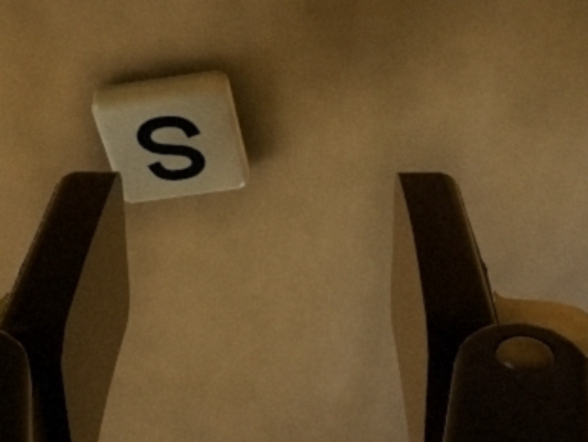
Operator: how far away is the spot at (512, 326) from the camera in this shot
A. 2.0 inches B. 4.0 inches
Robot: B.
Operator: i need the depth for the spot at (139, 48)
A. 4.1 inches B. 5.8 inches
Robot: B.
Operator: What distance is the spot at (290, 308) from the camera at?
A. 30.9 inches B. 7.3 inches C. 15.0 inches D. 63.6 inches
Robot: B.
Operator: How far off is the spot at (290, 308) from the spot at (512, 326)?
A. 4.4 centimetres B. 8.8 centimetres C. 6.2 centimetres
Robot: B.
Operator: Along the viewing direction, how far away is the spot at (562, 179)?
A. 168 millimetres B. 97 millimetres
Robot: A.
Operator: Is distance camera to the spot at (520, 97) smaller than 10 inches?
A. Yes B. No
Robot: A.
